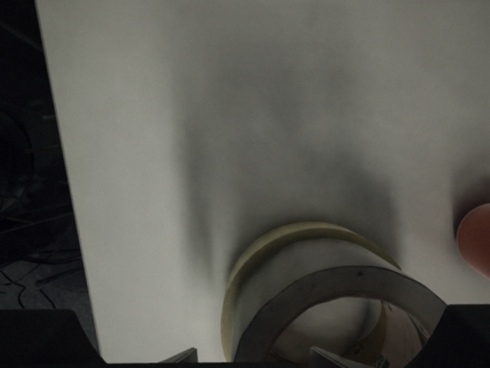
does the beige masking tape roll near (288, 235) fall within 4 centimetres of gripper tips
no

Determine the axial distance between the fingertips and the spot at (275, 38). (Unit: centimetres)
9.8 centimetres

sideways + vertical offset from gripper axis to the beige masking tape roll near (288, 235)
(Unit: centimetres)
right 2.0 centimetres, up 4.7 centimetres

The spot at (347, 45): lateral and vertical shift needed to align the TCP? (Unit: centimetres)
right 6.2 centimetres, up 15.2 centimetres

